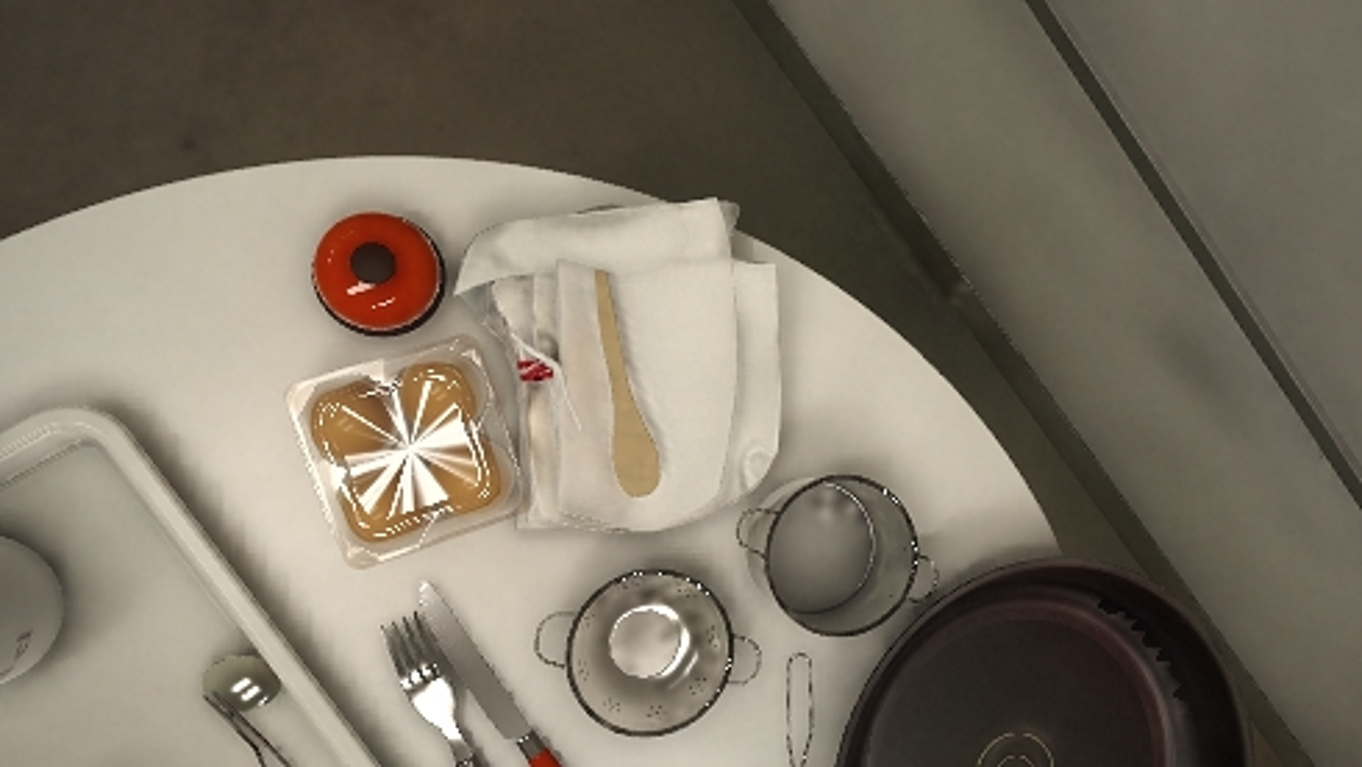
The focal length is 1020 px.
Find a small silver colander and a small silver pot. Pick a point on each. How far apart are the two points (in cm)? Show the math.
Small silver colander: pixel (660, 623), depth ~ 63.5 cm
Small silver pot: pixel (863, 534), depth ~ 68.3 cm
Gap across the image ~ 13.8 cm
Depth gap = 68.3 - 63.5 = 4.8 cm
Distance = sqrt(gap across the image**2 + depth gap**2) = sqrt(13.8**2 + 4.8**2) = 14.6 cm
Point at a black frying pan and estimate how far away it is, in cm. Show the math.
Location: (1074, 732)
Opposite edges: (840, 747), (1252, 747)
Size in the image = 1252 - 840 = 412 px
True size ~ 29.5 cm
Distance from the camera = focal length * true size / size in the image = 1020 * 29.5 / 412 = 73.0 cm
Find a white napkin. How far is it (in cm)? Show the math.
Location: (532, 279)
Opposite edges: (610, 206), (634, 530)
Size in the image = sqrt((634 - 610)**2 + (530 - 206)**2) = 325 px
True size ~ 19.2 cm
Distance from the camera = focal length * true size / size in the image = 1020 * 19.2 / 325 = 60.3 cm
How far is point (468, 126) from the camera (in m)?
1.30
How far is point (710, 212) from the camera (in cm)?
60.6
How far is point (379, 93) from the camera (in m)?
1.27
